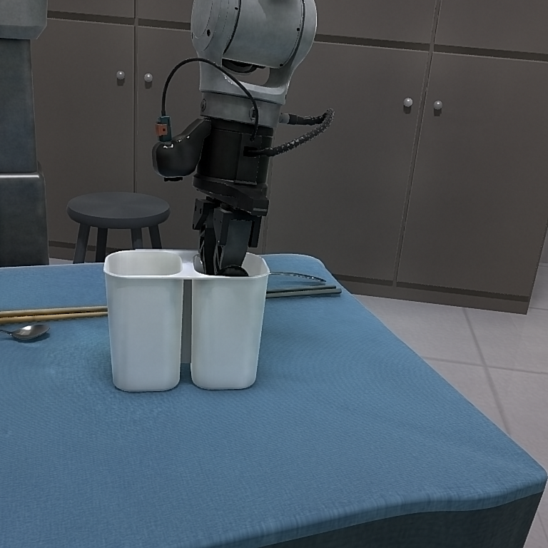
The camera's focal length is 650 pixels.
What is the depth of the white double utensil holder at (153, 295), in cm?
62.5
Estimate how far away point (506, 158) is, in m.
2.071
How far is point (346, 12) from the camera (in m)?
1.977
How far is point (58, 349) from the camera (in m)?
0.713
